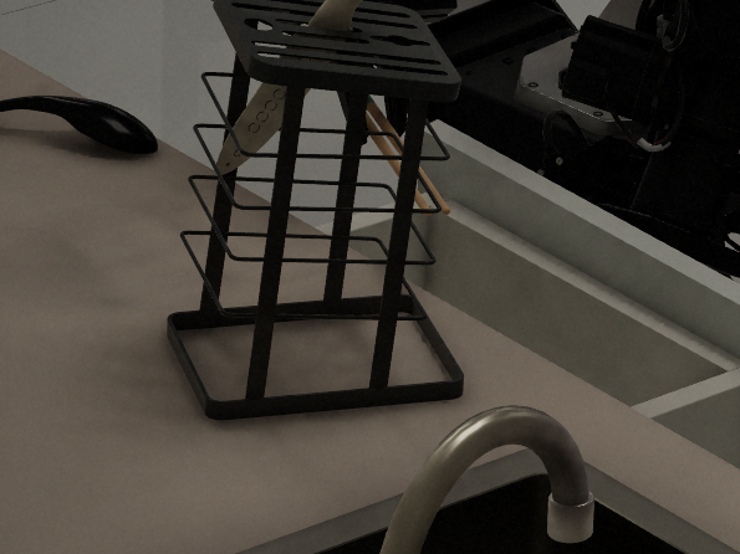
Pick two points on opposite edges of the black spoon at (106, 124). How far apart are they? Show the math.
Real size ≈ 9.1 cm
Edges: (22, 96), (157, 141)
Apparent size = sqrt((157 - 22)^2 + (141 - 96)^2) = 142 px
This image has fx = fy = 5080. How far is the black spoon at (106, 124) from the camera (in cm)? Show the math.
Distance = focal length * real size / apparent size = 5080 * 9.1 / 142 = 325.5 cm
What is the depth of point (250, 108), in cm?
288.6
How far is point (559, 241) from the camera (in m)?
3.24
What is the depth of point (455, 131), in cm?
331.5
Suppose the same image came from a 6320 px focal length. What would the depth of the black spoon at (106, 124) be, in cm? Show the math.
Distance = focal length * real size / apparent size = 6320 * 9.1 / 142 = 405.0 cm
